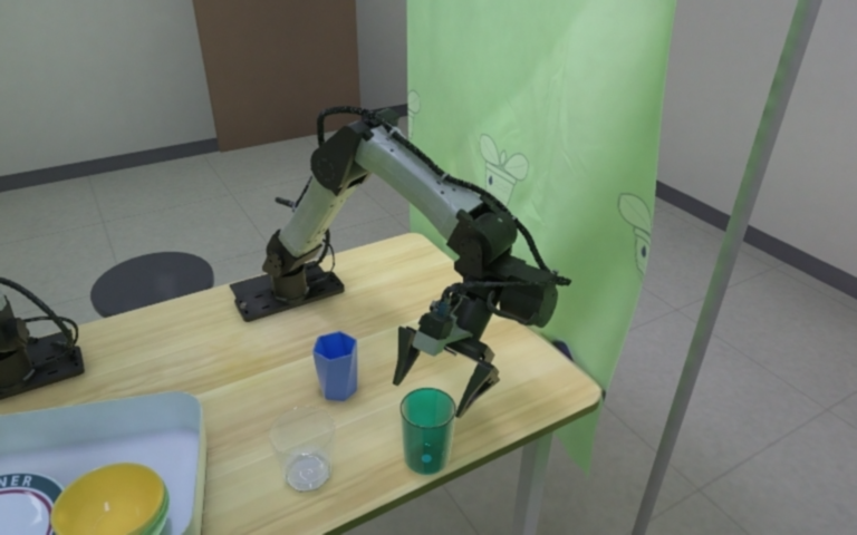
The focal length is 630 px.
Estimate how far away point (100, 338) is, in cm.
109.9
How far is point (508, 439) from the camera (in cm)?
91.9
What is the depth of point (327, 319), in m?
1.152
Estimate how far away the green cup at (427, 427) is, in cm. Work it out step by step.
Real size ~ 11.6 cm
Edge pixels: (427, 387), (427, 474)
Size in the image = 474 - 387 = 87 px
Depth = focal length * real size / size in the image = 630 * 11.6 / 87 = 84.0 cm
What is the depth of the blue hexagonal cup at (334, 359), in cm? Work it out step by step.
Real size ~ 10.5 cm
Edge pixels: (334, 332), (334, 400)
Size in the image = 400 - 332 = 68 px
Depth = focal length * real size / size in the image = 630 * 10.5 / 68 = 97.3 cm
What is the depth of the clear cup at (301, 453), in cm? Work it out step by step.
Real size ~ 11.2 cm
Edge pixels: (301, 405), (301, 492)
Size in the image = 492 - 405 = 87 px
Depth = focal length * real size / size in the image = 630 * 11.2 / 87 = 81.1 cm
